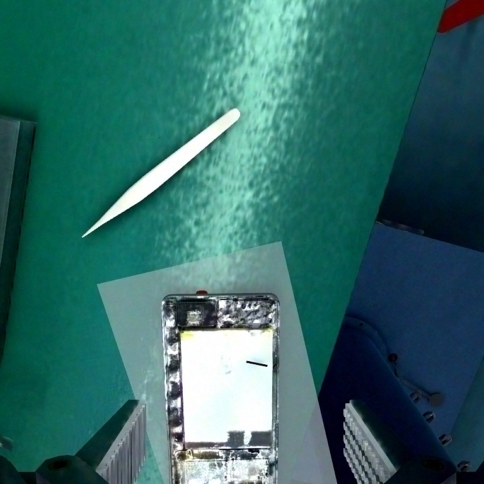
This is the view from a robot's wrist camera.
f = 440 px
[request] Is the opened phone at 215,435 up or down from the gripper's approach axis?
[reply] down
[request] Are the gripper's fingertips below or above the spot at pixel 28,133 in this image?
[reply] below
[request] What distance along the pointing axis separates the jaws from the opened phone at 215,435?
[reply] 11.1 cm
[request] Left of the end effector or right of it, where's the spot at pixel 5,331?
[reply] left
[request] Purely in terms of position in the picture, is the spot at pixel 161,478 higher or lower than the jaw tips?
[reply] lower
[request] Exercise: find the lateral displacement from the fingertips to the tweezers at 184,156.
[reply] left by 3.5 cm
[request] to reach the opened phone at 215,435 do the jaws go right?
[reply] no
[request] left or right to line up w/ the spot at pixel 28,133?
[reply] left
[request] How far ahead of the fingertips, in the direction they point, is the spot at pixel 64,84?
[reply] 6.7 cm
